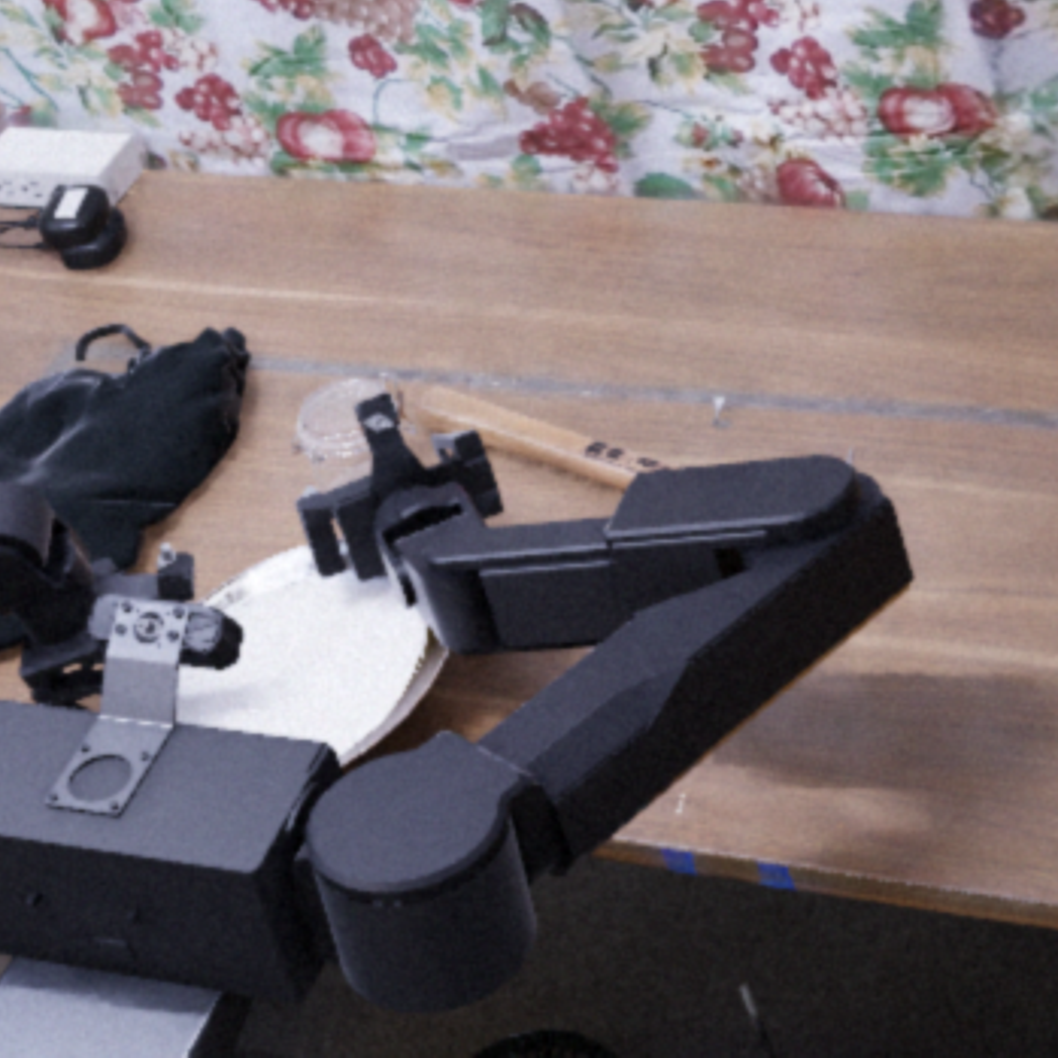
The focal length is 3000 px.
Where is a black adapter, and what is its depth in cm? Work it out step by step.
Pixel: (65, 216)
Edges: (39, 216), (109, 216)
Apparent span = 109 - 39 = 70 px
Real span ≈ 6.2 cm
Distance from the camera = focal length * real span / apparent span = 3000 * 6.2 / 70 = 265.7 cm
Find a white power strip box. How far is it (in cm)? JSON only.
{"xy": [1, 171], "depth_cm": 280.0}
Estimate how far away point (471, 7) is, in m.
2.560
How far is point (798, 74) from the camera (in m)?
2.508
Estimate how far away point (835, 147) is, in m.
2.537
